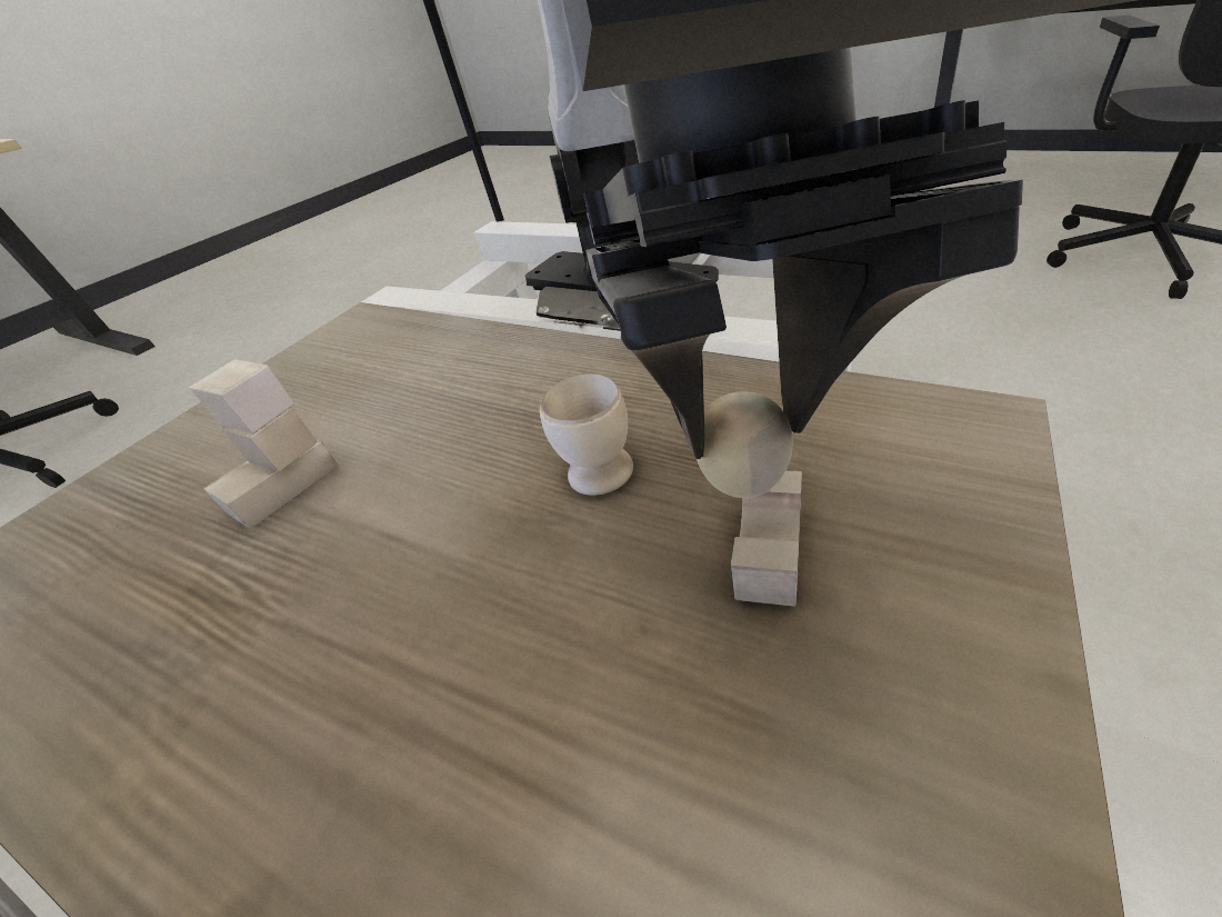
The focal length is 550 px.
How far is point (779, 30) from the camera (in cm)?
6.2
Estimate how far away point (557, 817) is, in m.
0.206
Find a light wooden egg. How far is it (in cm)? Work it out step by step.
Position in the image: (732, 447)
Edge pixels: (738, 497), (754, 392)
Span in pixels = √((754 − 738)² + (497 − 392)²) = 106 px
Actual span ≈ 4.4 cm
Depth = focal length × actual span / span in pixels = 550 × 4.4 / 106 = 22.8 cm
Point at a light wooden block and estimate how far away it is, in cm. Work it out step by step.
Position in the image: (252, 396)
Edge pixels: (213, 415), (273, 373)
Span in pixels = √((273 − 213)² + (415 − 373)²) = 73 px
Actual span ≈ 4.2 cm
Depth = focal length × actual span / span in pixels = 550 × 4.2 / 73 = 31.6 cm
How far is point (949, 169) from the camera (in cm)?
11.6
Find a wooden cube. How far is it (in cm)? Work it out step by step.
Position in the image: (276, 436)
Edge pixels: (243, 454), (296, 414)
Span in pixels = √((296 − 243)² + (454 − 414)²) = 66 px
Actual span ≈ 4.0 cm
Depth = focal length × actual span / span in pixels = 550 × 4.0 / 66 = 33.3 cm
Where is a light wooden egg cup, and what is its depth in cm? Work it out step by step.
Position in the image: (584, 444)
Edge pixels: (571, 376), (609, 492)
Span in pixels = √((609 − 571)² + (492 − 376)²) = 122 px
Actual span ≈ 7.2 cm
Depth = focal length × actual span / span in pixels = 550 × 7.2 / 122 = 32.5 cm
